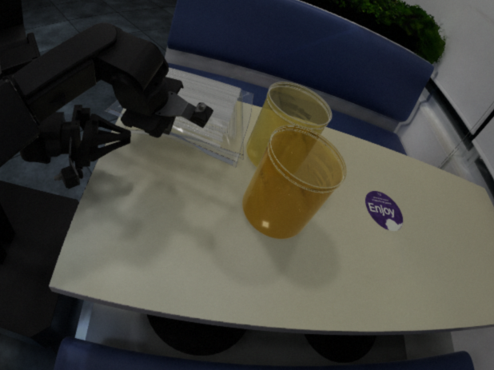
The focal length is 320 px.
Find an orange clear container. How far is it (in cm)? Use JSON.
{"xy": [281, 200], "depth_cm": 50.9}
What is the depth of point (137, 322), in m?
1.114
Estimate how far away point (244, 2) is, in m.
1.263
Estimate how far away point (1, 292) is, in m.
0.887
